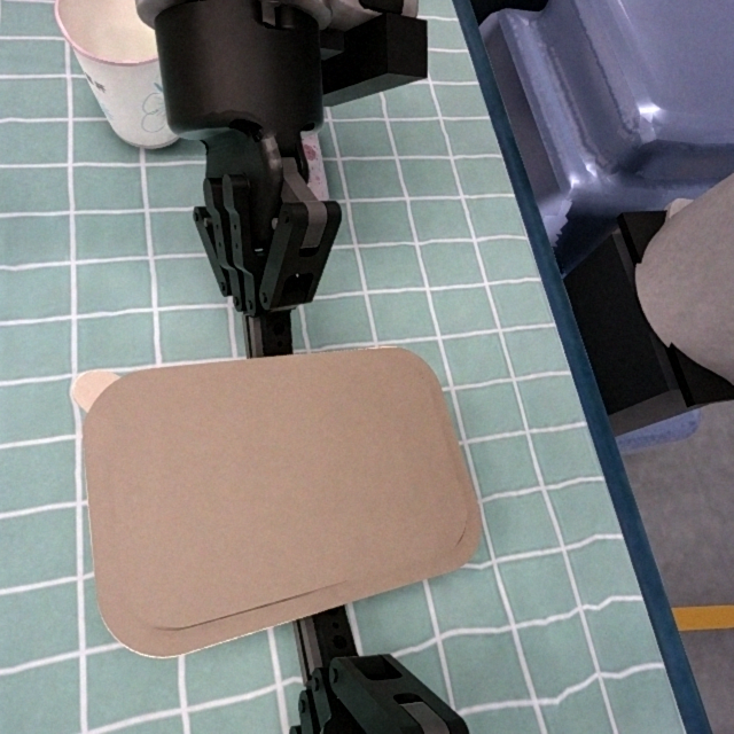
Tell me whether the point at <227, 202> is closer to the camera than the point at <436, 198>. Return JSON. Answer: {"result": true}
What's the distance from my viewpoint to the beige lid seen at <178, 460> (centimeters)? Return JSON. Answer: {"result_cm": 24.2}
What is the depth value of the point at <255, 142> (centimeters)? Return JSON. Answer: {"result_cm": 24.0}
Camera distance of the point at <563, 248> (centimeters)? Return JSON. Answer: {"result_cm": 61.5}
